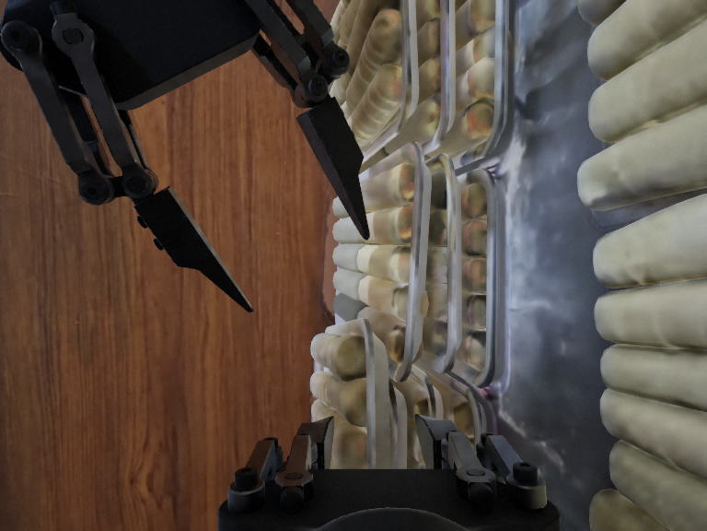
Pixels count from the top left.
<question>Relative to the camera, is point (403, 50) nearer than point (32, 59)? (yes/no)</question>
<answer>no</answer>
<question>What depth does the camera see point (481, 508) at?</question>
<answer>~11.0 cm</answer>
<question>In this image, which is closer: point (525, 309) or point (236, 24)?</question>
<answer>point (236, 24)</answer>
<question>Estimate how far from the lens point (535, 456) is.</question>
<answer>~24.7 cm</answer>
